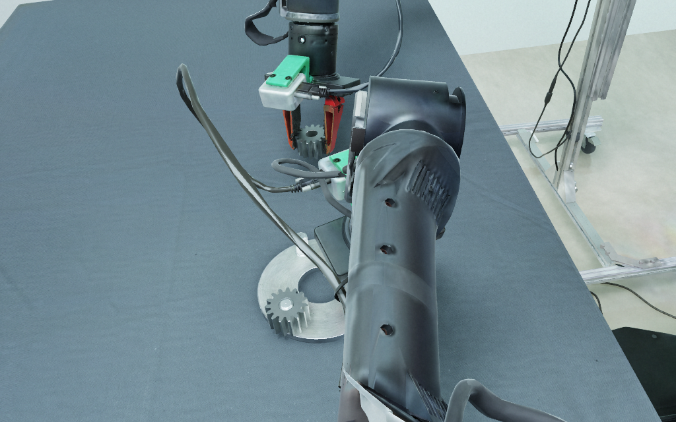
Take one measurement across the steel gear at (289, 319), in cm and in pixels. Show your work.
True size ≈ 4.4 cm
Opposite edges: (284, 292), (292, 336)
Size in the image = √((292 - 284)² + (336 - 292)²) = 45 px
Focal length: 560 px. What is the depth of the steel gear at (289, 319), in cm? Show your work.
Distance = focal length · true size / size in the image = 560 · 4.4 / 45 = 54.8 cm
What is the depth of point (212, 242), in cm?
66.8
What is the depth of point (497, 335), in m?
0.544
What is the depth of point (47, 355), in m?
0.569
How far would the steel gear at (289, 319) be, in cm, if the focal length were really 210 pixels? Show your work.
Distance = focal length · true size / size in the image = 210 · 4.4 / 45 = 20.5 cm
